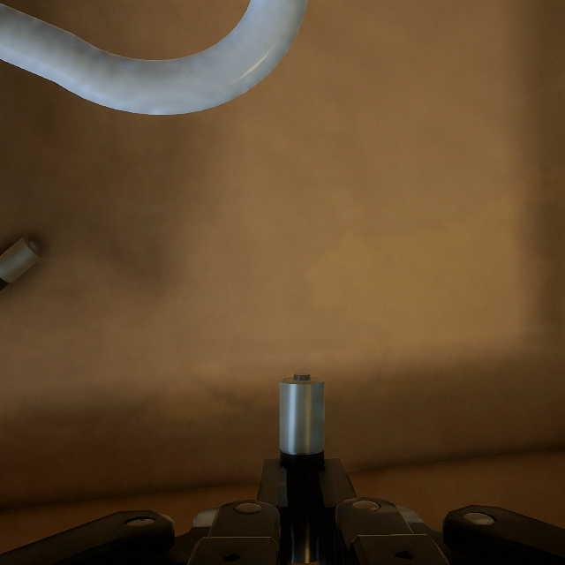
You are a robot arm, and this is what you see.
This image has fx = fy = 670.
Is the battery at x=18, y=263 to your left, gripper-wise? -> yes
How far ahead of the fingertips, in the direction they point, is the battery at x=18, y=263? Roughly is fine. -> 4 inches
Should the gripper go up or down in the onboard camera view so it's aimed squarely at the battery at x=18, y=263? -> up
